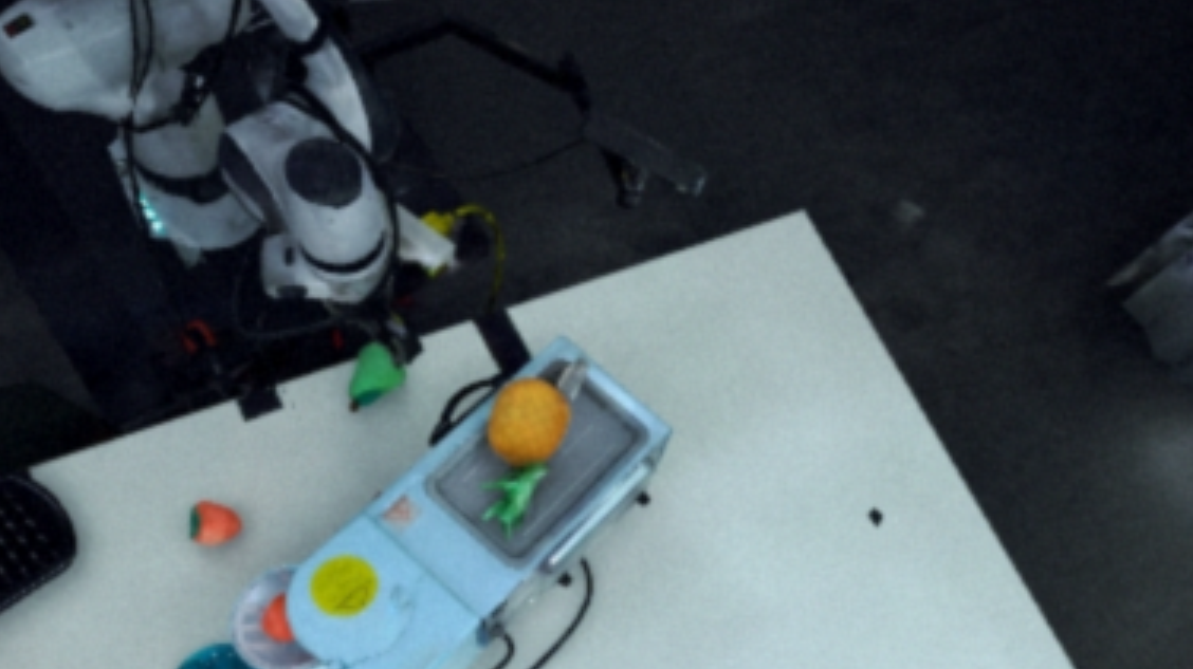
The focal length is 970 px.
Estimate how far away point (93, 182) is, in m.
1.358
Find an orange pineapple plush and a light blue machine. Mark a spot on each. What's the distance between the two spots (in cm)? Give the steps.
Orange pineapple plush: at (525, 445), depth ~ 104.3 cm
Light blue machine: at (436, 610), depth ~ 101.5 cm
Offset in the image plane ~ 19.4 cm
Depth offset = 104.3 - 101.5 = 2.8 cm
Straight-line distance = sqrt(offset in the image plane**2 + depth offset**2) = sqrt(19.4**2 + 2.8**2) = 19.6 cm
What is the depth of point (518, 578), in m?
1.051
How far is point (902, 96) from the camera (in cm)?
273.7
